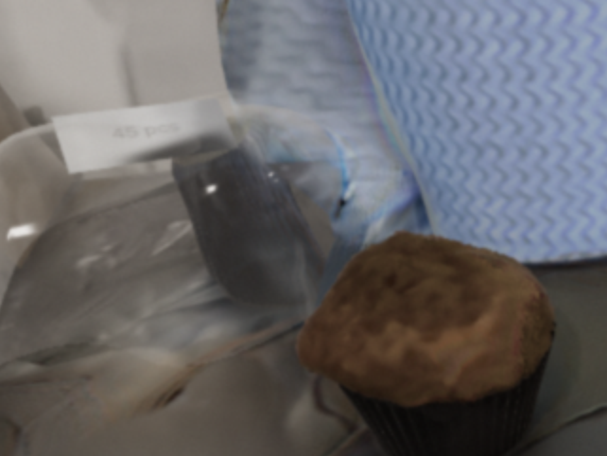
the brown muffin at (x=435, y=373) depth value - 0.301 m.
farther from lens, the spot at (x=481, y=349) or the spot at (x=2, y=371) - The spot at (x=2, y=371).
d(the brown muffin at (x=435, y=373), the blue wiping cloth roll at (x=541, y=89)) - 0.139 m.
the blue wiping cloth roll at (x=541, y=89) depth (from camera) - 0.392 m.
the spot at (x=428, y=424) observed depth - 0.312 m.
the spot at (x=398, y=341) depth (from camera) - 0.307 m.
distance from camera to the spot at (x=275, y=46) - 0.445 m.
